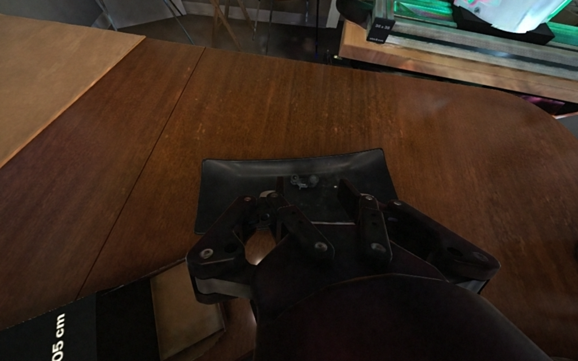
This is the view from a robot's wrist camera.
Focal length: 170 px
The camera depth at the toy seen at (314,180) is 22 cm.
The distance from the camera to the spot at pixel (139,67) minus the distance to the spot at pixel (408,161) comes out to 4 cm.
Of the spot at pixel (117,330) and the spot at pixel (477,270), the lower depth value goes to the spot at pixel (477,270).
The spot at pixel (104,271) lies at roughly 20 cm from the camera.
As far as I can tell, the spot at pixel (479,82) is 37 cm from the camera.
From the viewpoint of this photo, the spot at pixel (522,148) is 31 cm away.
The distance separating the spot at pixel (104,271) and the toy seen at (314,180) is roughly 27 cm.
